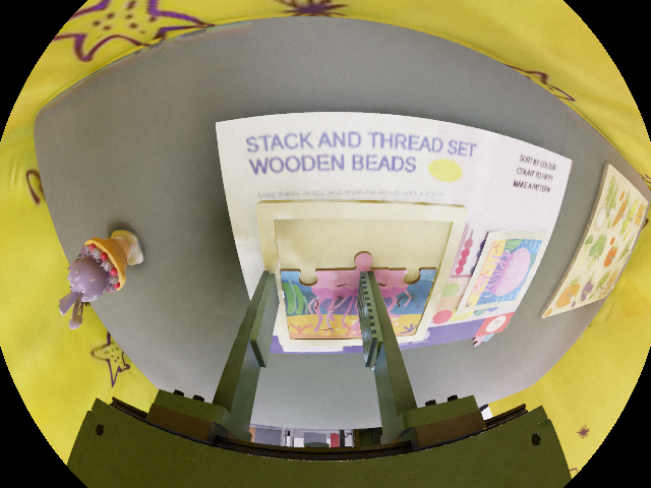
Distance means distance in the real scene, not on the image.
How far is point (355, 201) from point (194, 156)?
0.11m

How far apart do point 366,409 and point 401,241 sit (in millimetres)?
354

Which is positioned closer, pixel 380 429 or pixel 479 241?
pixel 479 241

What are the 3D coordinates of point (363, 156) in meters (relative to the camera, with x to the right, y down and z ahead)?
(0.017, -0.039, 0.099)

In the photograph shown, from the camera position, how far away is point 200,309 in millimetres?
200

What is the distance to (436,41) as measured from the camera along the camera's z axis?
0.09 m

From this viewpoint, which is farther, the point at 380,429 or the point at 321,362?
the point at 380,429

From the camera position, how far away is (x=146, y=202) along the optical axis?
0.473ft

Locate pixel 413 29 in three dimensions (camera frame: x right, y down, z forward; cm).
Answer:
(5.2, -12.7, 9.1)

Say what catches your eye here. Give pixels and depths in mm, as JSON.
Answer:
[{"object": "jellyfish picture card", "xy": [508, 261], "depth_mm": 128}, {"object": "wooden puzzle tray", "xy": [317, 236], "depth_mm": 117}, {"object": "wooden vegetable puzzle board", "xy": [578, 269], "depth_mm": 177}]

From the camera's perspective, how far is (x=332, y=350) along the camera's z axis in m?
0.17

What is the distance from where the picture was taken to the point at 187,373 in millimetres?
277

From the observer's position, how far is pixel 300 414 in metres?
0.34

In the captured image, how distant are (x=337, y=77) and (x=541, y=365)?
2.232ft

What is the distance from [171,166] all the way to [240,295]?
0.12 meters

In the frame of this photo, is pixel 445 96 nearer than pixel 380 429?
Yes

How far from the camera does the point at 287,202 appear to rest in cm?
10.6

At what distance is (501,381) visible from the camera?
33.6 cm
